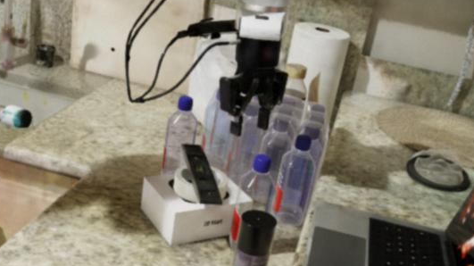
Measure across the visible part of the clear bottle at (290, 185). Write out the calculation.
Physical size: about 6.7 cm
Edge pixels: (276, 183), (310, 190)
Size in the image = sqrt((310 - 276)^2 + (190 - 183)^2) = 35 px
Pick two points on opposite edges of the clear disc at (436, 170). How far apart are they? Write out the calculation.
Physical size: about 12.6 cm
Edge pixels: (406, 168), (465, 172)
Size in the image = sqrt((465 - 406)^2 + (172 - 168)^2) = 59 px
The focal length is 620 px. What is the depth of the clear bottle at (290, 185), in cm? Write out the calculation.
Depth = focal length * physical size / size in the image = 620 * 6.7 / 35 = 118.7 cm
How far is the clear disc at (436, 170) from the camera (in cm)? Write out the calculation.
Depth = focal length * physical size / size in the image = 620 * 12.6 / 59 = 132.4 cm
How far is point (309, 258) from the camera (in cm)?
88.2
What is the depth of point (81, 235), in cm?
107.7
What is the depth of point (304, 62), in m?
1.579
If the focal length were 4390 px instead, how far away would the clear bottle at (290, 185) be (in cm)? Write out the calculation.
Depth = focal length * physical size / size in the image = 4390 * 6.7 / 35 = 840.4 cm
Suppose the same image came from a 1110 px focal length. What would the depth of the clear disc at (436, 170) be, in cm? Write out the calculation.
Depth = focal length * physical size / size in the image = 1110 * 12.6 / 59 = 237.1 cm
